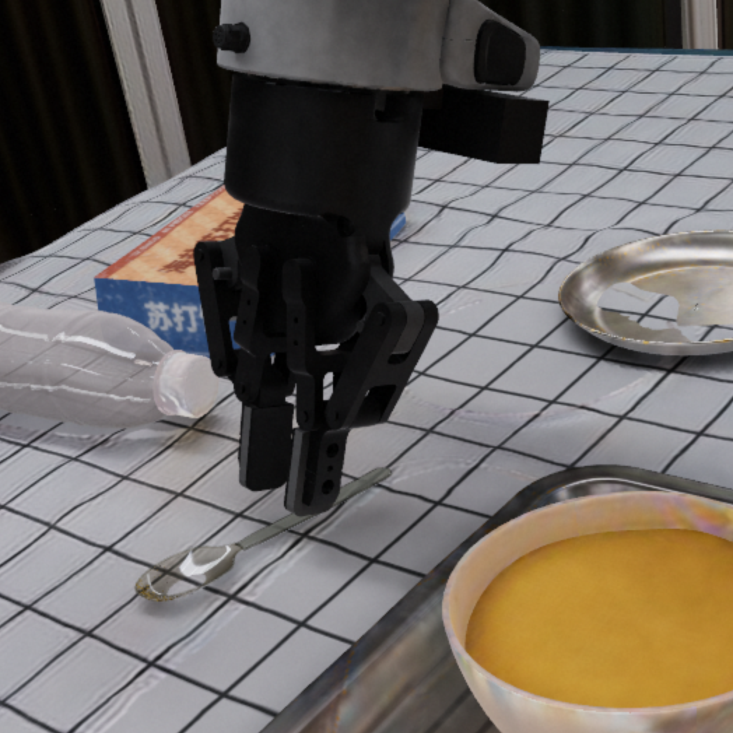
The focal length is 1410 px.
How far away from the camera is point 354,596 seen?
561 millimetres

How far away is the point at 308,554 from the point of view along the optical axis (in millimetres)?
591

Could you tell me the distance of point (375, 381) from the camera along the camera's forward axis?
54.2 centimetres

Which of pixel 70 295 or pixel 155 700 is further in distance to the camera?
pixel 70 295

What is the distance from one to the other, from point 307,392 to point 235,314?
67 millimetres

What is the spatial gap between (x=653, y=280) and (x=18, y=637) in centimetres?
39.7

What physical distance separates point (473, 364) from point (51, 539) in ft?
0.76

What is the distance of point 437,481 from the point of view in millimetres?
627

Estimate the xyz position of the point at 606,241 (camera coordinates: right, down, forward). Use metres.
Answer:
(0.138, -0.071, 0.830)

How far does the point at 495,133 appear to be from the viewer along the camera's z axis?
1.857 ft

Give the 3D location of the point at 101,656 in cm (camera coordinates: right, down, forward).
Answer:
(-10.5, 11.5, 54.8)

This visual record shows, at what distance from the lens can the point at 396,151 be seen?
1.777 ft

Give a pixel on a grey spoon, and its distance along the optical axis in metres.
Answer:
(209, 564), 0.592 metres

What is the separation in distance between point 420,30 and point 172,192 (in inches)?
20.58

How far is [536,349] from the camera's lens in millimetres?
728

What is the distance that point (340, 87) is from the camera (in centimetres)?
52.9
